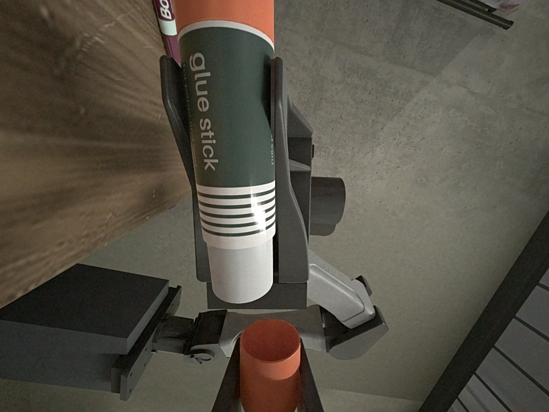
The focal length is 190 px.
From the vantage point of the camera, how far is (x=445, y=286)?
101.8cm

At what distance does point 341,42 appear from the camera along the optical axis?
707 millimetres

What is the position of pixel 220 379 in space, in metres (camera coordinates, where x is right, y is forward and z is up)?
(-0.318, 1.139, -1.023)

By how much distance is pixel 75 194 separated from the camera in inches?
6.41

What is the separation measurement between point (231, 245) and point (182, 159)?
0.113 feet

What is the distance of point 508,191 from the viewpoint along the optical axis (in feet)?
2.911

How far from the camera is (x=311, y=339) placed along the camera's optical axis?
13.70 inches

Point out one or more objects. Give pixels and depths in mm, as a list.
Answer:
- glue stick [220,47]: 45 mm

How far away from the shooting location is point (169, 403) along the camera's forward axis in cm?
117.7

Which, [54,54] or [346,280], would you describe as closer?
[54,54]

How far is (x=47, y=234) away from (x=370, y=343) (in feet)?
1.395

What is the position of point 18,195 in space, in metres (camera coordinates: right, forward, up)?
(-0.164, 0.124, 0.007)

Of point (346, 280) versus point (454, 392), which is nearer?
point (346, 280)

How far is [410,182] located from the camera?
858 millimetres

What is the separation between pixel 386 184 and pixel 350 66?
0.496 meters

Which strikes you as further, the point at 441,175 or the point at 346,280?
the point at 441,175

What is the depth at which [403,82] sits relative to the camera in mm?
750

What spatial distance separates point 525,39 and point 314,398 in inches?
52.40
